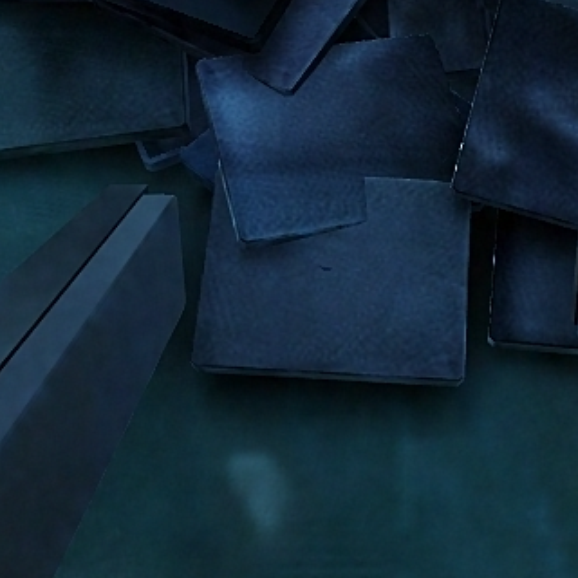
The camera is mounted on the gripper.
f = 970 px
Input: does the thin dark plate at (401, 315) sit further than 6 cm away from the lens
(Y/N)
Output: Y.
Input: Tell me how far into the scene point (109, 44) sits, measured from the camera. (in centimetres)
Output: 13.1 cm.
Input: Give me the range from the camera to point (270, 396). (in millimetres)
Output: 114 mm.
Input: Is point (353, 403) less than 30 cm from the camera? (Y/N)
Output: Y.
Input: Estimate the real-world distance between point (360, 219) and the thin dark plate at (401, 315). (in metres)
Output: 0.013 m.
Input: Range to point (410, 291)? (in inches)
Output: 4.4 in.
